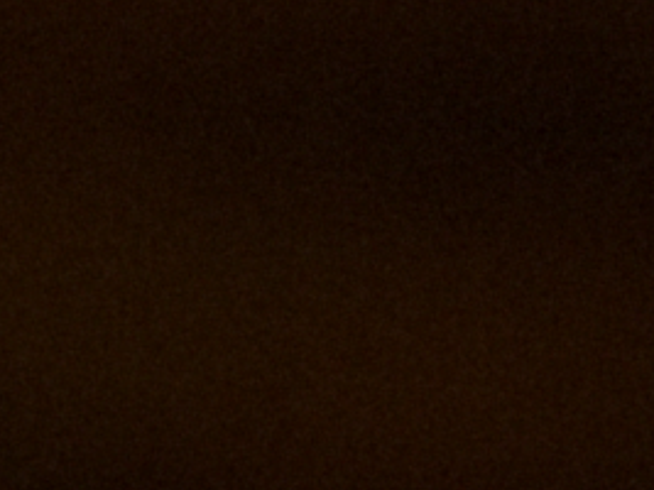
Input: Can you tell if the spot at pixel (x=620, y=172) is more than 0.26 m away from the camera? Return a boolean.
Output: True
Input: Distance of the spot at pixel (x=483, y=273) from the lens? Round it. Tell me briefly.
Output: The spot at pixel (x=483, y=273) sits 0.62 m from the camera.
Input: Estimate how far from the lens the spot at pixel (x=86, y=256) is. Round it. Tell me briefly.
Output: The distance from the camera to the spot at pixel (x=86, y=256) is 0.64 m.
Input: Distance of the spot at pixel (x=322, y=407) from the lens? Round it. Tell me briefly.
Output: The range from the camera to the spot at pixel (x=322, y=407) is 0.64 m.
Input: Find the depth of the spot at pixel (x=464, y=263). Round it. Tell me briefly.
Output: Looking through the camera, the spot at pixel (x=464, y=263) is about 0.62 m away.
